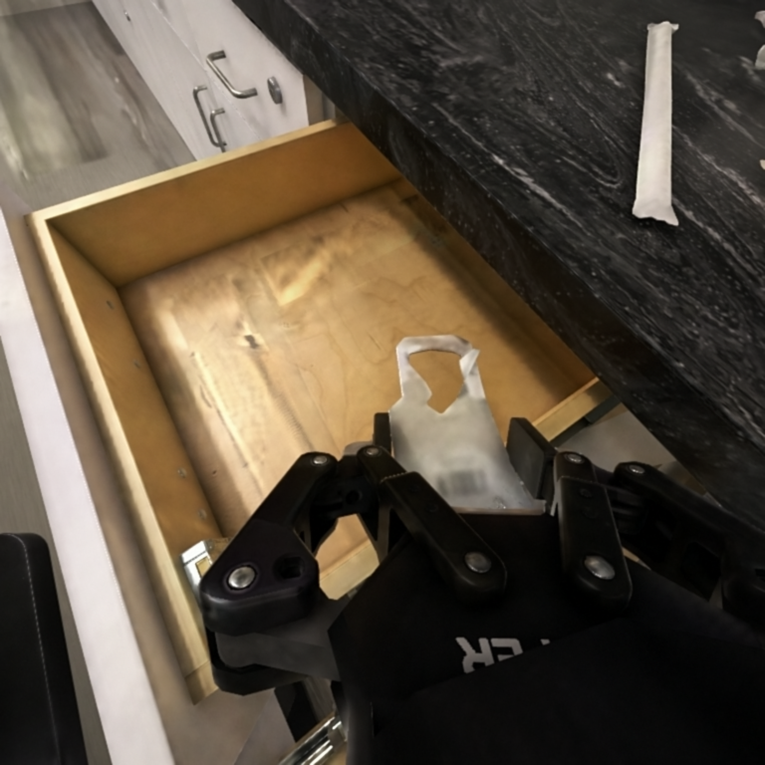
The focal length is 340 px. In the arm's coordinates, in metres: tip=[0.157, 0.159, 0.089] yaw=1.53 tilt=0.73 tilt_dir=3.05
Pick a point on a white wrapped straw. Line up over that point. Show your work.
White wrapped straw: at (658, 192)
Spot straight below the gripper: (414, 466)
Gap right in the image: about 0.109 m
Gap up in the image: about 0.121 m
Image right, in the arm's axes = (cos(yaw), sin(yaw)) = (cos(1.53), sin(1.53)) = (0.041, 0.999)
Image up, in the arm's axes = (-sin(yaw), cos(yaw)) = (-0.999, 0.041)
Move = gap right * image right + gap up * image up = 0.109 * (0.041, 0.999) + 0.121 * (-0.999, 0.041) = (-0.116, 0.114) m
Target = tip + move = (0.157, 0.159) + (-0.116, 0.114) = (0.041, 0.273) m
Length of the move = sqrt((-0.116)^2 + 0.114^2) = 0.163 m
Already lined up (within 0.02 m)? 0.163 >= 0.02, so no
